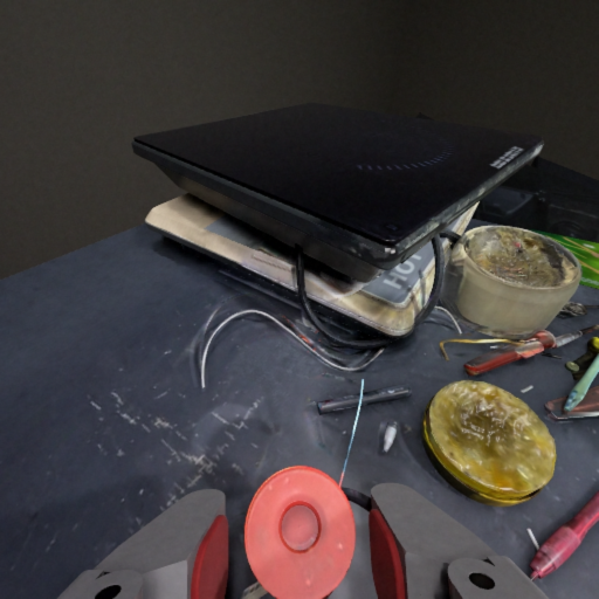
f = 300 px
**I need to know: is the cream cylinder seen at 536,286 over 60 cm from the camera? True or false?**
False.

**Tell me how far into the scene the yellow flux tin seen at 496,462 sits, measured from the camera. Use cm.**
18.1 cm.

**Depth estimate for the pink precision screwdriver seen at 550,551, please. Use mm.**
158 mm.

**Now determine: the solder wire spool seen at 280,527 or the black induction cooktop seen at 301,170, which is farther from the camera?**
The black induction cooktop.

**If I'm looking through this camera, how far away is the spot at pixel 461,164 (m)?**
0.258 m.

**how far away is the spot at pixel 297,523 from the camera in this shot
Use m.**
0.123 m.

